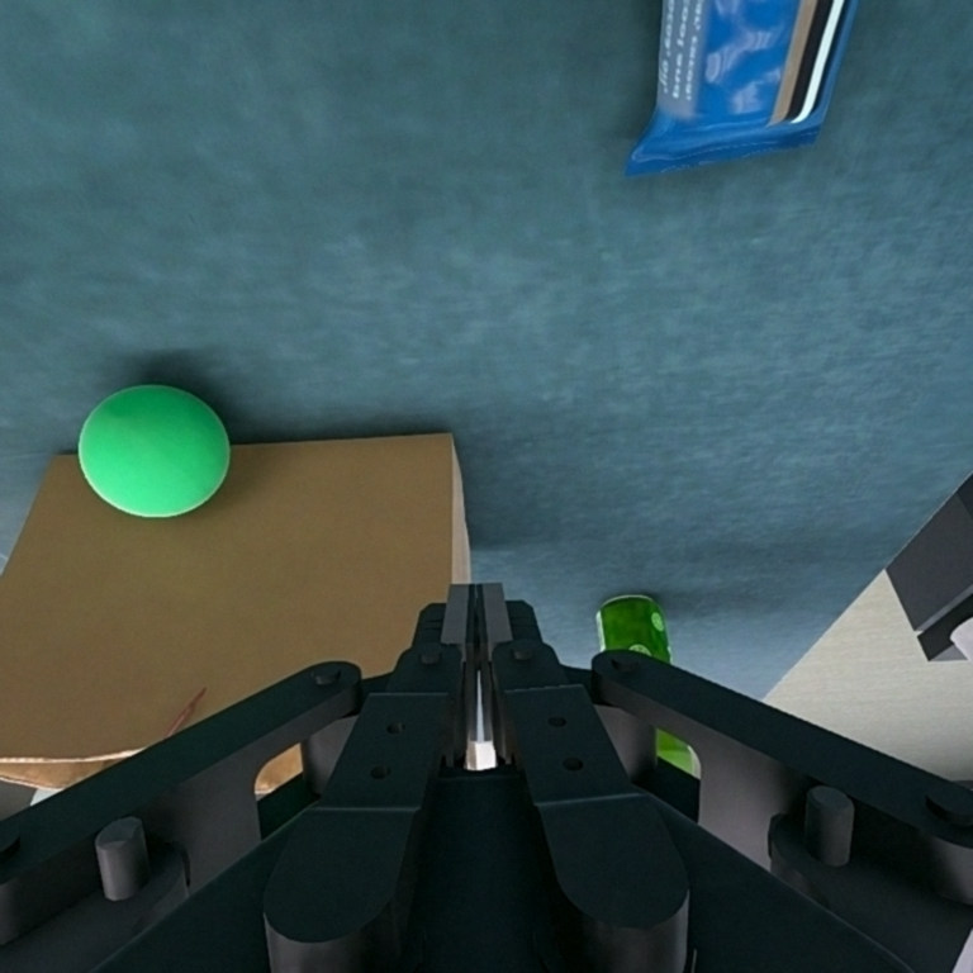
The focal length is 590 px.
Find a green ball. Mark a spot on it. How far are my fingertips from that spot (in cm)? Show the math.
Where the fingertips would meet: pixel (477, 629), depth ≈ 15.1 cm
Green ball: pixel (175, 454), depth ≈ 26.4 cm
Ahead = object depth - fingertip depth = 26.4 - 15.1 = 11.3 cm
Right of the fingertips ≈ -13.6 cm
Down from the fingertips ≈ -5.1 cm
Straight-line distance = sqrt(ahead^2 + right^2 + down^2) = sqrt(11.3^2 + (-13.6)^2 + (-5.1)^2) = 18.4 cm
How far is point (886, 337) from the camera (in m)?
0.28
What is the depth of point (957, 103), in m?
0.20
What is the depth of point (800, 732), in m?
0.09
